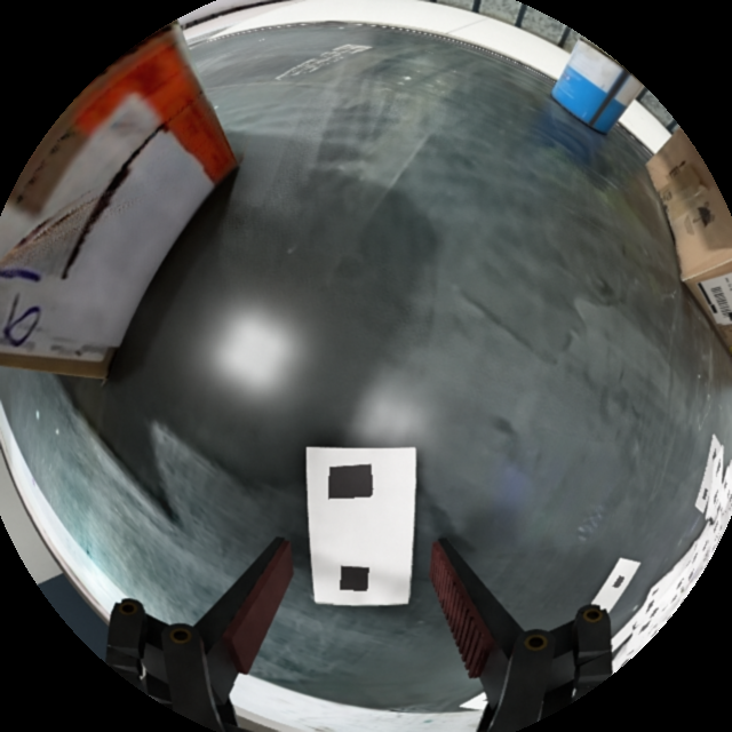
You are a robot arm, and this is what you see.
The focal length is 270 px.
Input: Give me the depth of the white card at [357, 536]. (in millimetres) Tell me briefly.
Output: Approximately 111 mm.
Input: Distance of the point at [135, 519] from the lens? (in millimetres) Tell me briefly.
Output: About 117 mm from the camera.
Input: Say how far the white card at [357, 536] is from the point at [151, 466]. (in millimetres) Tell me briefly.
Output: roughly 130 mm
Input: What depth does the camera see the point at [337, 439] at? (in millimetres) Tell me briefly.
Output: Depth: 127 mm.
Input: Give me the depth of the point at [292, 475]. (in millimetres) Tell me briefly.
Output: Approximately 124 mm.
